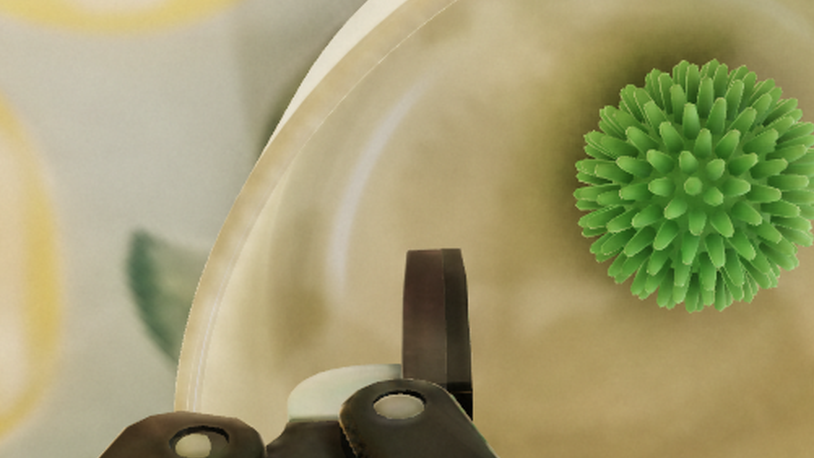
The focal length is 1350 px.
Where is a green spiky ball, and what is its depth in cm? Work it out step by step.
Pixel: (735, 185)
Edges: (610, 276), (787, 99)
Size in pixels = √((787 - 610)² + (276 - 99)²) = 250 px
Physical size ≈ 3.8 cm
Depth = focal length × physical size / size in pixels = 1350 × 3.8 / 250 = 20.5 cm
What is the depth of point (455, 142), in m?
0.218
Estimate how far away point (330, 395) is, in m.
0.139
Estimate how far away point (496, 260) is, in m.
0.231
